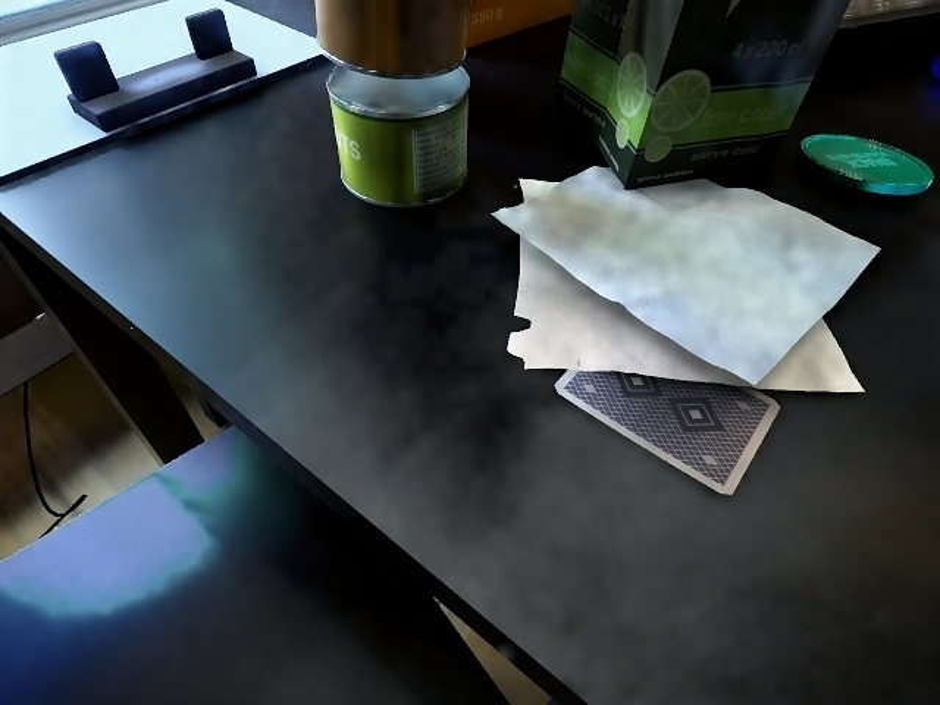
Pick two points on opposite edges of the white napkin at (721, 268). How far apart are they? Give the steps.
True size ≈ 16.6 cm
Endpoints: (555, 185), (820, 318)
Apparent size = sqrt((820 - 555)^2 + (318 - 185)^2) = 297 px
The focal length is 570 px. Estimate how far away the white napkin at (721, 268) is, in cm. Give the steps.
Depth = focal length * true size / apparent size = 570 * 16.6 / 297 = 31.9 cm
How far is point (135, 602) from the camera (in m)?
0.48
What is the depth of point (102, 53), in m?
0.40
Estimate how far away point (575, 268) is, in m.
0.30
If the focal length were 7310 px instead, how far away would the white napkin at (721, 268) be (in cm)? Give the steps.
Depth = focal length * true size / apparent size = 7310 * 16.6 / 297 = 408.6 cm
